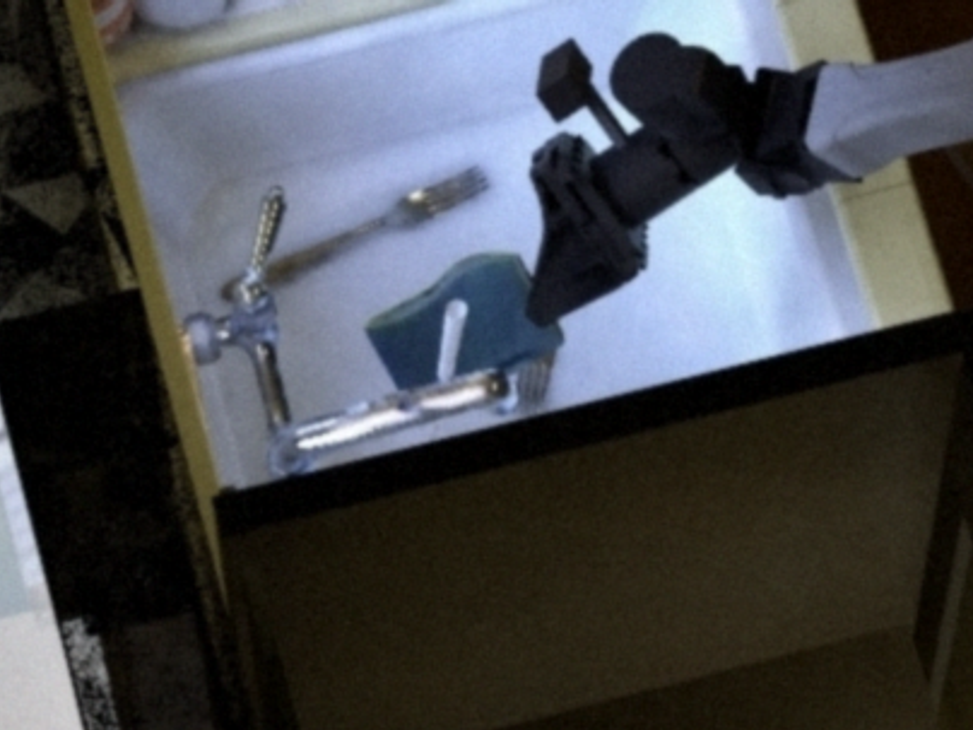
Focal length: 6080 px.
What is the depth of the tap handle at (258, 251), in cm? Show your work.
Physical size ≈ 8.7 cm
Endpoints: (246, 310), (273, 186)
Apparent size = √((273 − 246)² + (310 − 186)²) = 127 px
Distance = focal length × physical size ÷ apparent size = 6080 × 8.7 ÷ 127 = 416.5 cm
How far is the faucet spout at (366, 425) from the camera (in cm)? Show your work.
Physical size ≈ 17.0 cm
Endpoints: (270, 451), (517, 385)
Apparent size = √((517 − 270)² + (451 − 385)²) = 256 px
Distance = focal length × physical size ÷ apparent size = 6080 × 17.0 ÷ 256 = 403.8 cm
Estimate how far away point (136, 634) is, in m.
2.944
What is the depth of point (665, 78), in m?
4.037
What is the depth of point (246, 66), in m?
4.302
